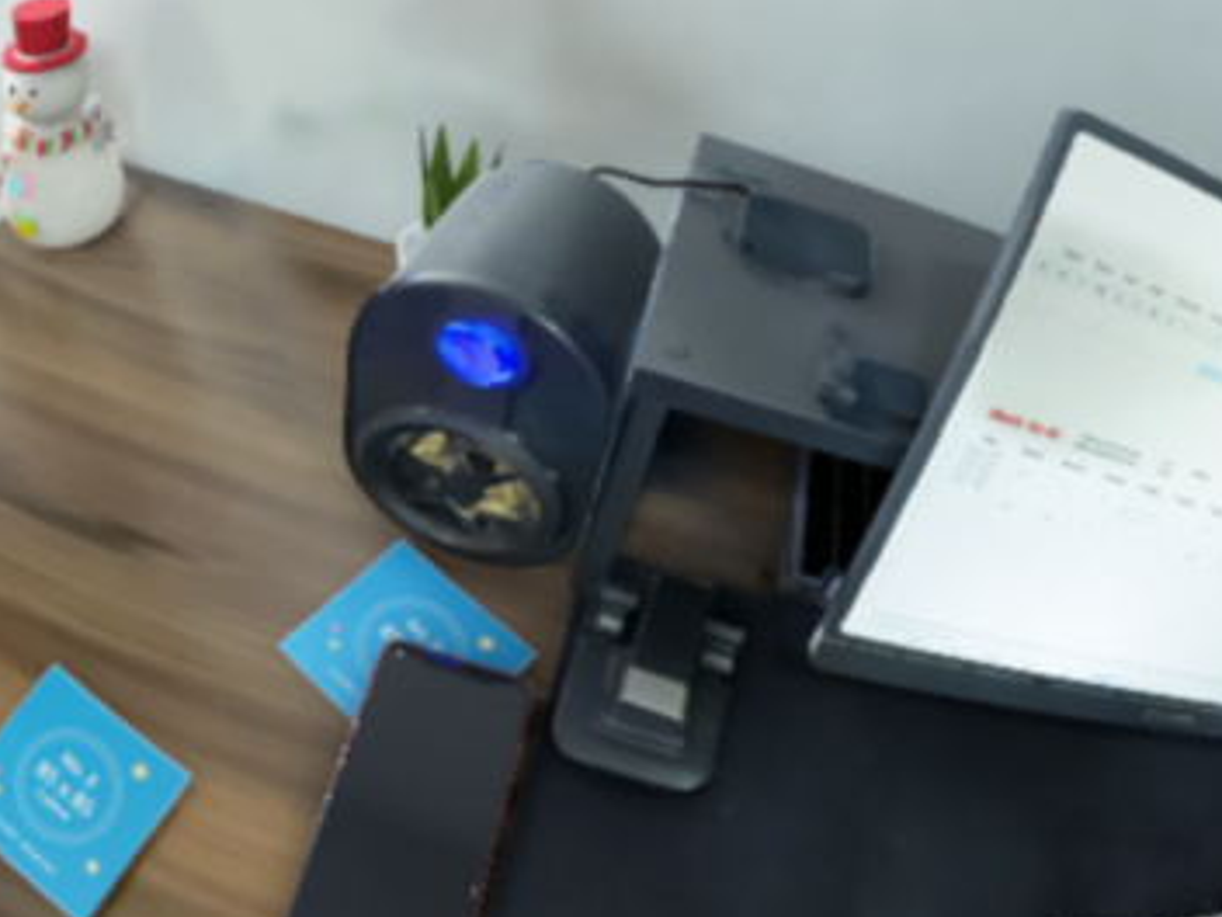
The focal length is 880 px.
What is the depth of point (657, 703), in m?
0.38
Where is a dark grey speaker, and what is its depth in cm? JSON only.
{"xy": [470, 373], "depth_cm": 34.0}
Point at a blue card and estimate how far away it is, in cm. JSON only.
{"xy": [91, 793], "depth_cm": 28.2}
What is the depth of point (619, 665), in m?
0.40
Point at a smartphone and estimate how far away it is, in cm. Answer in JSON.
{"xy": [411, 904], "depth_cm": 29.6}
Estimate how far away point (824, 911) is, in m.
0.35
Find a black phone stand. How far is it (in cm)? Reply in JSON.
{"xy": [640, 686], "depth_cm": 38.2}
